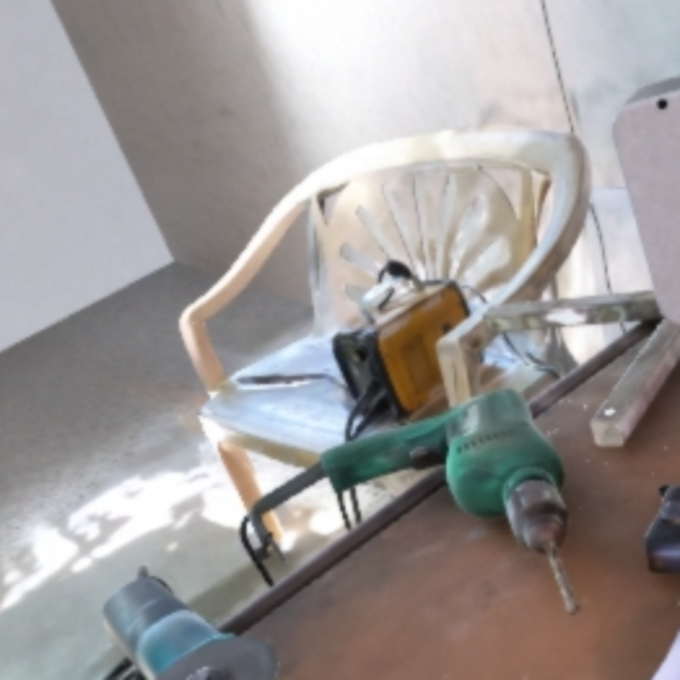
Of the green electric drill at pixel 504,460 and the yellow welding machine at pixel 395,346, the camera is closer to the green electric drill.
Of point 494,359 and point 647,138, the camera is closer to point 647,138.
Of point 460,598 and the white plastic chair at pixel 279,406, the camera is closer to point 460,598.
